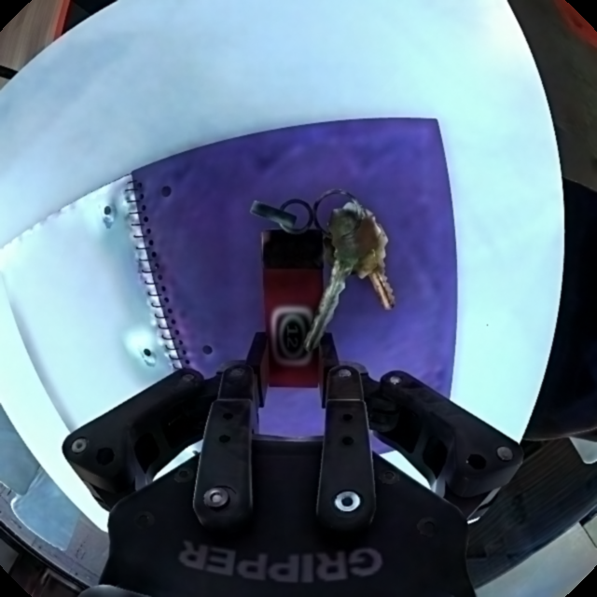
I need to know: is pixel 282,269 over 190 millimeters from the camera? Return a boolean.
false
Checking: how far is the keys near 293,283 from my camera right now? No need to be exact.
13 centimeters
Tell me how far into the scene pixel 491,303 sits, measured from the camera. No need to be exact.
18 centimeters
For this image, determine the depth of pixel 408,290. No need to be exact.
17 centimeters
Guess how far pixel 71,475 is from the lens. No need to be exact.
27 centimeters
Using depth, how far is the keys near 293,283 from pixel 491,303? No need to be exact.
16 centimeters
